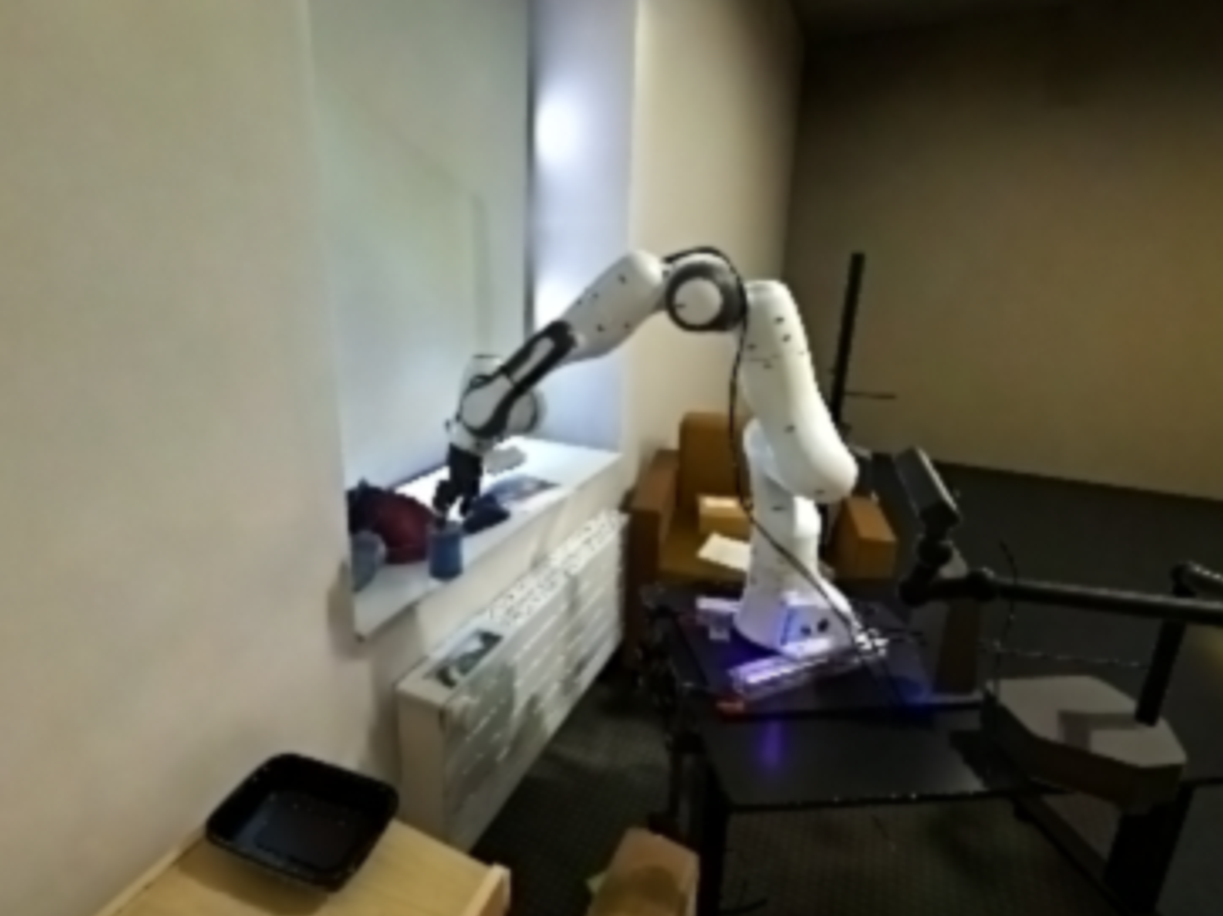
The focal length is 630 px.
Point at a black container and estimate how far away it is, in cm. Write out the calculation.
Position in the image: (292, 839)
Opposite edges: (233, 789), (374, 846)
Span in pixels = √((374 − 233)² + (846 − 789)²) = 152 px
Physical span ≈ 20.6 cm
Depth = focal length × physical span ÷ span in pixels = 630 × 20.6 ÷ 152 = 85.4 cm
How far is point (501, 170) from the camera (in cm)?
208.2
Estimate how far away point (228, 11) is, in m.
0.816
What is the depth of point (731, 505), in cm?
235.1
